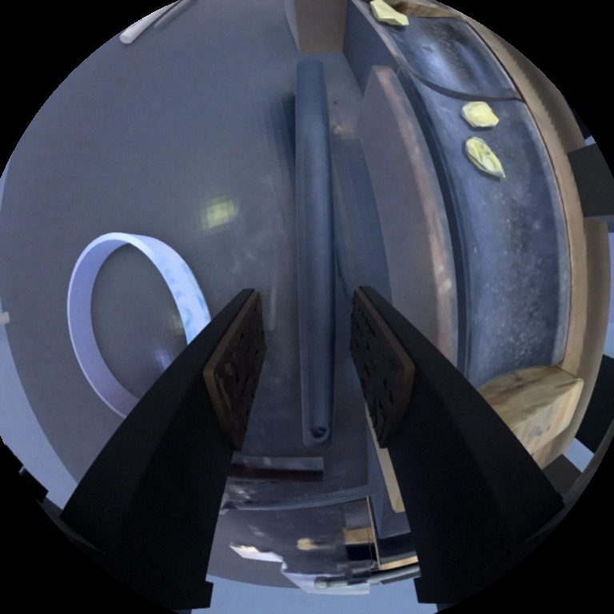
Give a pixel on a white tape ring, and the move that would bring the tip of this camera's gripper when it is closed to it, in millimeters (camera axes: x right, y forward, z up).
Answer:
(181, 289), offset (-48, -3, 12)

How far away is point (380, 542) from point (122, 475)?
0.123 meters

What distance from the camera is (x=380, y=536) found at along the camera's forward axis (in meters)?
0.066

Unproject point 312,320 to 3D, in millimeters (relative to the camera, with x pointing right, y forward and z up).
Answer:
(2, 80, -5)

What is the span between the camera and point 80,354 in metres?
0.088

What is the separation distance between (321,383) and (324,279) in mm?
39

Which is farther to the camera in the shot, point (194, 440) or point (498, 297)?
point (498, 297)

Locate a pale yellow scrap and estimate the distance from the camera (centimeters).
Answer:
(482, 154), 4.8 centimeters

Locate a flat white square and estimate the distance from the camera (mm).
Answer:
(246, 550), 132 mm

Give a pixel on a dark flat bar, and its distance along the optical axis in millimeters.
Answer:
(309, 177), 72 millimeters

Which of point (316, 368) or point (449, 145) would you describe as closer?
point (449, 145)

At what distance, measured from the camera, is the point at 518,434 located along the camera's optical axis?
40mm

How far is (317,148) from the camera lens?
6.9 cm

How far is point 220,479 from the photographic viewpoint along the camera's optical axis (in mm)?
34

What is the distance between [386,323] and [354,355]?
2.7cm

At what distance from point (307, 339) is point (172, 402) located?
5.9cm

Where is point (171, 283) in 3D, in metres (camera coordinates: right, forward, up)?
(-0.051, 0.076, 0.009)

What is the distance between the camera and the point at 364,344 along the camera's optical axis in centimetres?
6.3

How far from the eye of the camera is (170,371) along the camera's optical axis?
33 mm

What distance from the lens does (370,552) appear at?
9.3 cm
